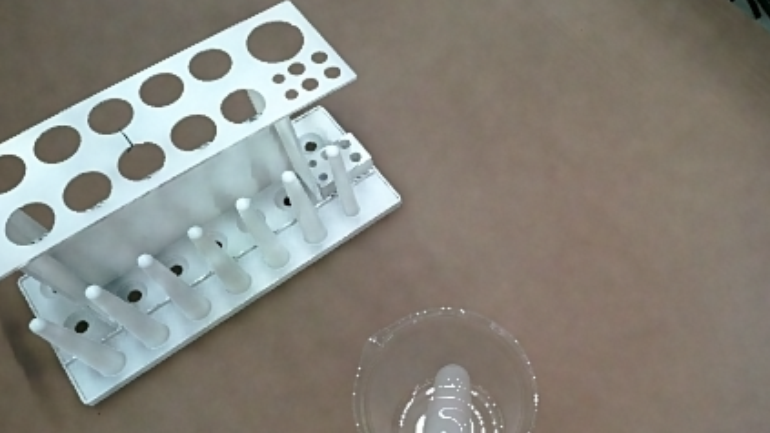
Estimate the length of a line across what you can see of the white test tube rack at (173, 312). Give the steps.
Actual size ≈ 14.1 cm
Edges: (93, 94), (216, 325)
Size in pixels = sqrt((216 - 93)^2 + (325 - 94)^2) = 262 px
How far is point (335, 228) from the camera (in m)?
0.382
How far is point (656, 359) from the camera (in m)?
0.353
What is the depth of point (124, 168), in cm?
40.5
